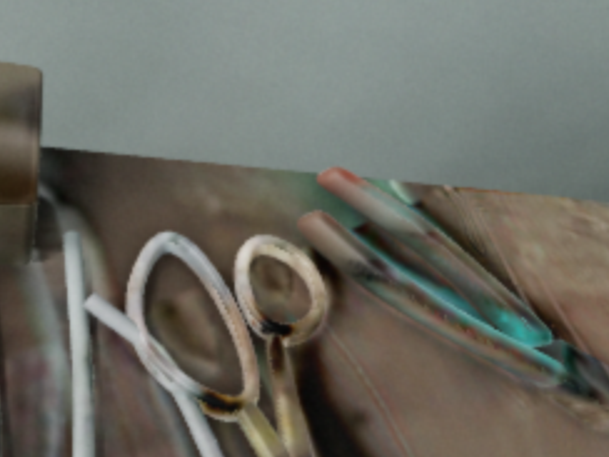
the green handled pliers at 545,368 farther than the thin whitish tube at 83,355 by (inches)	2.9
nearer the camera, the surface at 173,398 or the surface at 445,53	surface at 173,398
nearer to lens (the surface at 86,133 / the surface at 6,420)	surface at 6,420
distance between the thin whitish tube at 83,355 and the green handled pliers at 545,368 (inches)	7.8
